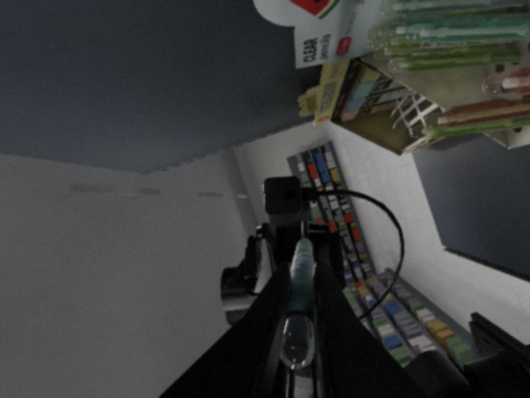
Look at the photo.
### What's the approach-axis offset to the box at (375, 108) from the fingertips in mm?
398 millimeters

### What's the approach-axis offset to the green pencil at (393, 64) from the fingertips in mm?
148 millimeters

### What's the approach-axis offset to the teal pencil at (516, 31) from the fingertips in mm?
134 millimeters

### What's the approach-axis offset to the brown pencil at (455, 115) from the fingertips in mm?
104 millimeters

